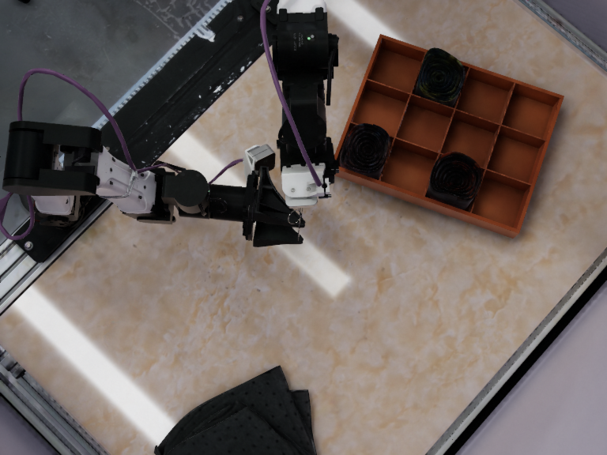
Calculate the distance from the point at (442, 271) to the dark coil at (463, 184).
0.16 m.
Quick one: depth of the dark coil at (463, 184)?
1.54 m.
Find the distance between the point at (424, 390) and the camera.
1.53 m.
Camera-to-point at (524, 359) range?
1.55 m.
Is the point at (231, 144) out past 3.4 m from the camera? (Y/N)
N.
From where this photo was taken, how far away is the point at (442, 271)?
1.57 m.
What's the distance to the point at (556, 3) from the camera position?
1.72 m.
